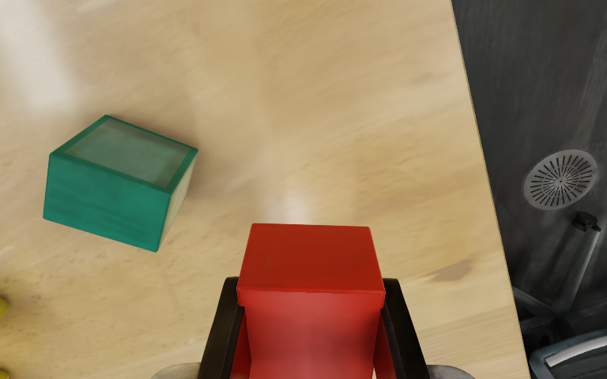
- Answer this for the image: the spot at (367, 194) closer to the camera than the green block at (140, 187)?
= nope
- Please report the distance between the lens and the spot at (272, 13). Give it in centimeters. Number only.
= 12.9
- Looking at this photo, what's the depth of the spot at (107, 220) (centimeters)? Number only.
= 12.7
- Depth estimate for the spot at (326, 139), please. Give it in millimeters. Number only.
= 153
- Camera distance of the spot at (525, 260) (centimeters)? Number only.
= 133.3
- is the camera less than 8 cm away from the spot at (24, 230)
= nope
